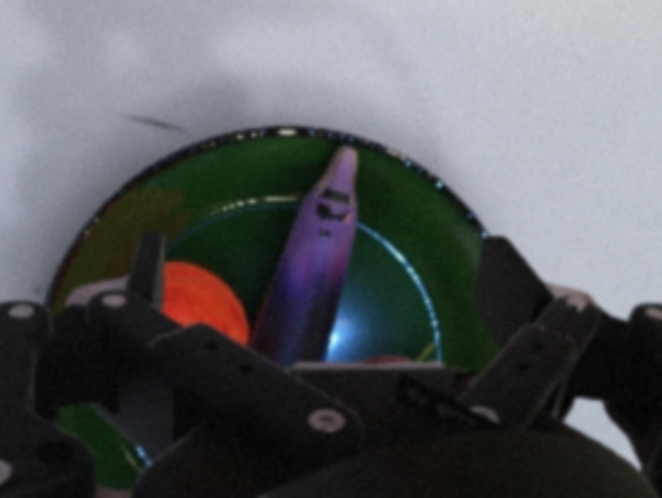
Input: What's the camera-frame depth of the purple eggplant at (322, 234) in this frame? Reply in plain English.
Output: Somewhere near 31.6 centimetres.
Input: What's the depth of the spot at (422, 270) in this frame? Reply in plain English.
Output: Somewhere near 36.0 centimetres.
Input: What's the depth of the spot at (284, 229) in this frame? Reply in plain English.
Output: Somewhere near 35.0 centimetres.
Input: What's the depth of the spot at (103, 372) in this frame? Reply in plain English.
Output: Somewhere near 14.7 centimetres.
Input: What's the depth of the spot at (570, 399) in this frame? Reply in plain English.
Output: Somewhere near 17.1 centimetres.
